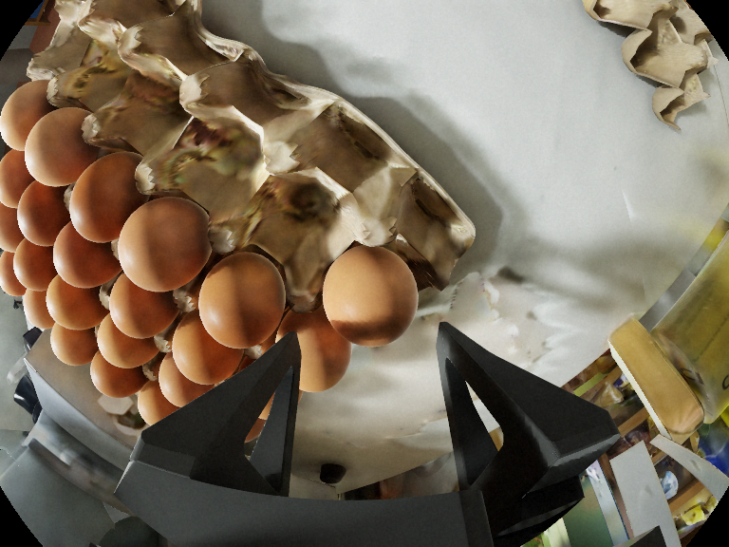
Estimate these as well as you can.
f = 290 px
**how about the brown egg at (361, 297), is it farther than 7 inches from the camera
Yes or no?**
No

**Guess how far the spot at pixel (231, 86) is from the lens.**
Approximately 3.7 inches

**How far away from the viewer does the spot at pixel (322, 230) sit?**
Approximately 6.0 inches

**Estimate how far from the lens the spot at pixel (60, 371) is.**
Approximately 6.1 inches

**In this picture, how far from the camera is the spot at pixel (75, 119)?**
Approximately 3.1 inches

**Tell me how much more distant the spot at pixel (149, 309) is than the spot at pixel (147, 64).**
Approximately 1.5 inches

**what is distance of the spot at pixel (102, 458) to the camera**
Approximately 8.6 inches

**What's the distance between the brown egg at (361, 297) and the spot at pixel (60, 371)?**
Approximately 11.9 inches

